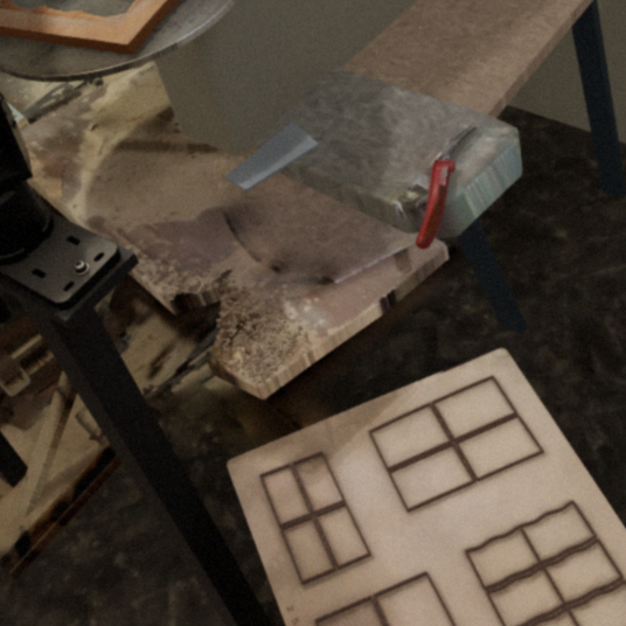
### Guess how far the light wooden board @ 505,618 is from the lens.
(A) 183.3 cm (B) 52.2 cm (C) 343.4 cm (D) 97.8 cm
(D)

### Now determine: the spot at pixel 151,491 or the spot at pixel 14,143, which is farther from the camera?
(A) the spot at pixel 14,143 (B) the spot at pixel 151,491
(B)

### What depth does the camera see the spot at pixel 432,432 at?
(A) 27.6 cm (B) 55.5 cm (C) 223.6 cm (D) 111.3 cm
(D)

